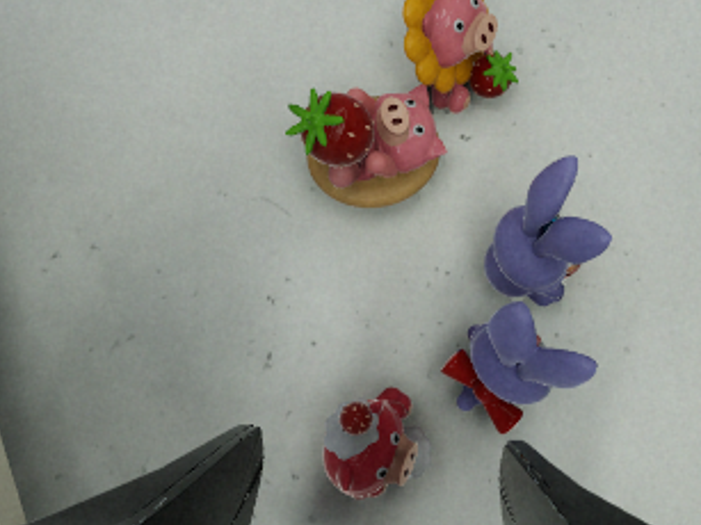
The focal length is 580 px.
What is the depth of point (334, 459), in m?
0.216
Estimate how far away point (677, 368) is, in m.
0.276
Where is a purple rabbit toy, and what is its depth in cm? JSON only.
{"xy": [505, 359], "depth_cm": 21.0}
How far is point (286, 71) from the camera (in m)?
0.292
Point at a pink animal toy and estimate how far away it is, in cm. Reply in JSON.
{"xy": [380, 149], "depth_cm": 26.0}
